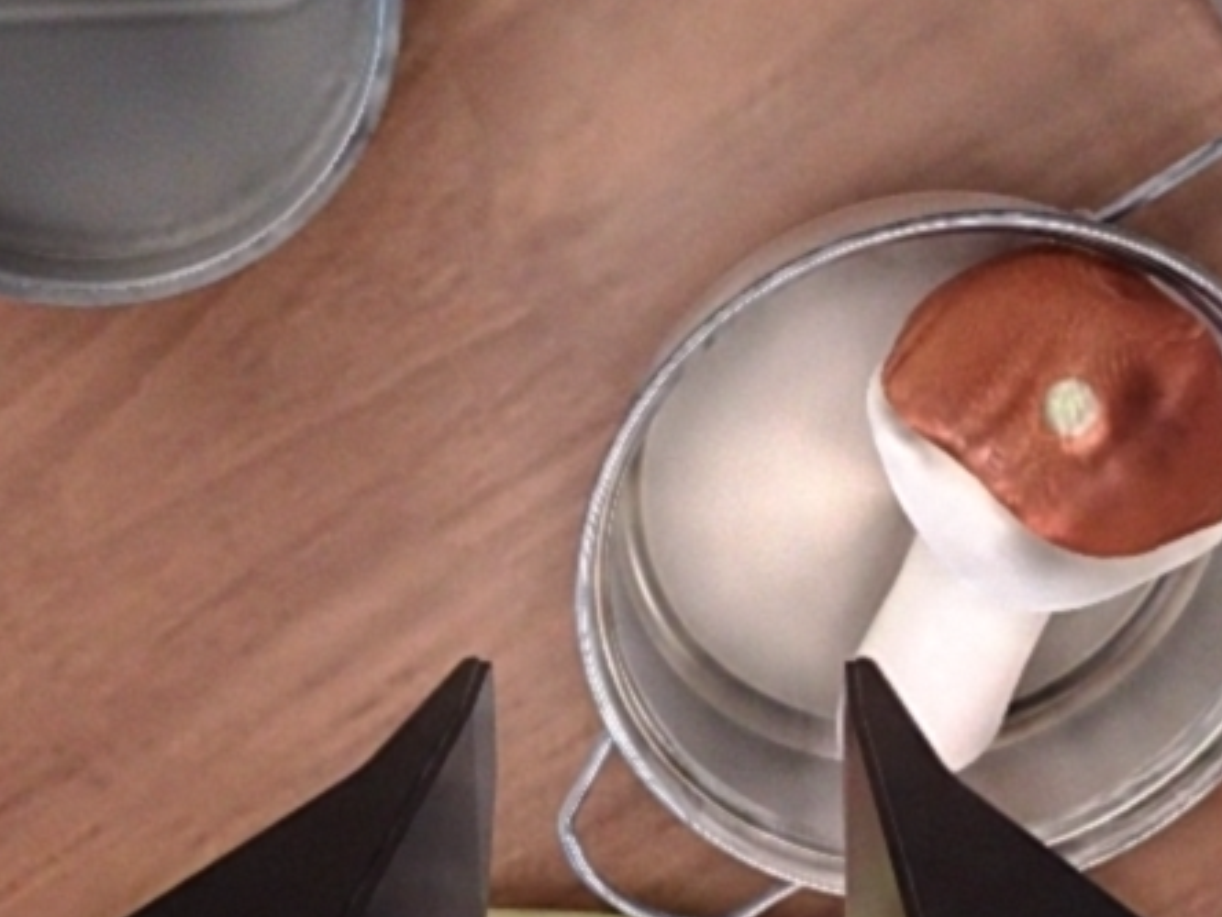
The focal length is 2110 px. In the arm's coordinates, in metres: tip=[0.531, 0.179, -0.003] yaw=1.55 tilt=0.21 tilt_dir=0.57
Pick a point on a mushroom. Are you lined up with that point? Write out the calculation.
Mushroom: pixel (1094, 477)
Going straight down, the gripper lands at: (627, 441)
Offset right in the image ≈ 0.053 m
Offset up in the image ≈ 0.001 m
Image right, in the arm's axes = (cos(yaw), sin(yaw)) = (cos(1.55), sin(1.55)) = (0.021, 1.000)
Image up, in the arm's axes = (-sin(yaw), cos(yaw)) = (-1.000, 0.021)
Move = offset right · image right + offset up · image up = 0.053 · (0.021, 1.000) + 0.001 · (-1.000, 0.021) = (0.000, 0.053) m
Target = tip + move = (0.531, 0.179) + (0.000, 0.053) = (0.531, 0.232) m
Distance to move = √(0.000² + 0.053²) = 0.053 m
Lined up (within 0.02 m)? 0.053 ≥ 0.02, so no
